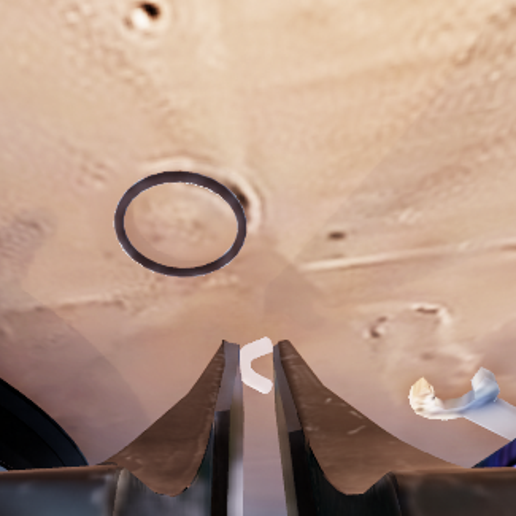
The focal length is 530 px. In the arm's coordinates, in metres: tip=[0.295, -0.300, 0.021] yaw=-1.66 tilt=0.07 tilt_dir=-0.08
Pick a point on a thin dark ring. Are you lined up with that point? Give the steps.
Thin dark ring: pixel (154, 180)
Spot straight below the gripper: (251, 303)
Gap right in the picture ≈ -0.019 m
Gap up in the picture ≈ 0.044 m
Picture right, in the arm's axes = (cos(yaw), sin(yaw)) = (cos(-1.66), sin(-1.66)) = (-0.089, -0.996)
Picture up, in the arm's axes = (-sin(yaw), cos(yaw)) = (0.996, -0.089)
Move = gap right × picture right + gap up × picture up = -0.019 × (-0.089, -0.996) + 0.044 × (0.996, -0.089) = (0.046, 0.015) m
New position = tip + move = (0.295, -0.300) + (0.046, 0.015) = (0.341, -0.285) m
Length of the move = √(0.046² + 0.015²) = 0.048 m
Lined up (within 0.02 m)? 0.048 ≥ 0.02, so no
